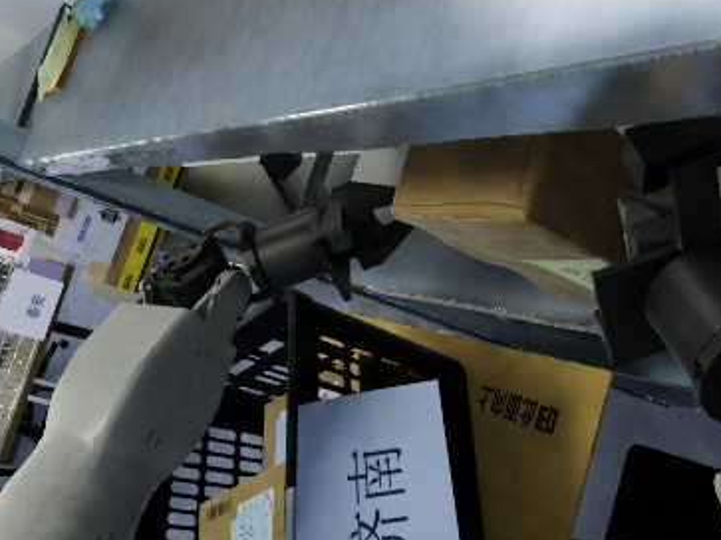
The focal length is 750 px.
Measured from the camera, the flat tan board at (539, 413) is 81.0cm away.
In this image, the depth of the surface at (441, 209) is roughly 51.0cm.
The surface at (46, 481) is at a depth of 53.7cm.
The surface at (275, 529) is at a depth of 77.4cm.
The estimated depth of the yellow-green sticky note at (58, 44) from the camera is 74.7cm.
